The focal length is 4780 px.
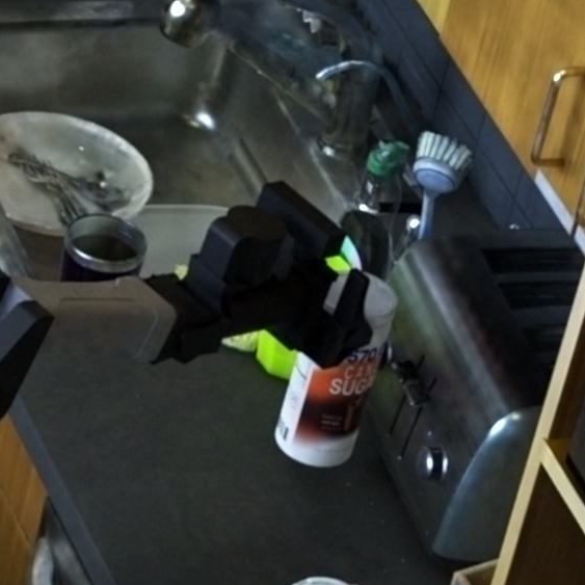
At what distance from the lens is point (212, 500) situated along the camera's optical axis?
4.550 meters

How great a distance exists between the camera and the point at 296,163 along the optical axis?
200.07 inches

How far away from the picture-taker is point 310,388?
4.514 m

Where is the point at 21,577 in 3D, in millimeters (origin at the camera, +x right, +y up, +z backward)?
(-268, -282, -4719)

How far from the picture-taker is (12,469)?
15.476ft

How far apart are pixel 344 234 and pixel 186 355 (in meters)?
0.186

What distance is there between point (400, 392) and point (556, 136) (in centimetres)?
46.0

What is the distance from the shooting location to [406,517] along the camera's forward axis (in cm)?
458.7

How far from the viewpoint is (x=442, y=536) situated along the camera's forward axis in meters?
4.480

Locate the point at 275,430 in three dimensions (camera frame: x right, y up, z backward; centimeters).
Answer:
(-1.6, -13.5, -465.6)

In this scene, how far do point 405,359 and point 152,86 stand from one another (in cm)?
77.4

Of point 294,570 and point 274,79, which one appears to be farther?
point 274,79

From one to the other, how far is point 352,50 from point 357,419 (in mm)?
563

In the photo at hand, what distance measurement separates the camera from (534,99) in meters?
4.232

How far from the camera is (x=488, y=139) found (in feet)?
16.431

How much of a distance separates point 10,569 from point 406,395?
483 millimetres

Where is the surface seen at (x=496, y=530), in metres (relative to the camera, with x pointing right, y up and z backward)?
(0.191, -0.223, -4.471)

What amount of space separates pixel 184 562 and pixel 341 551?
159 millimetres

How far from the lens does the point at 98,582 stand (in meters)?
4.461
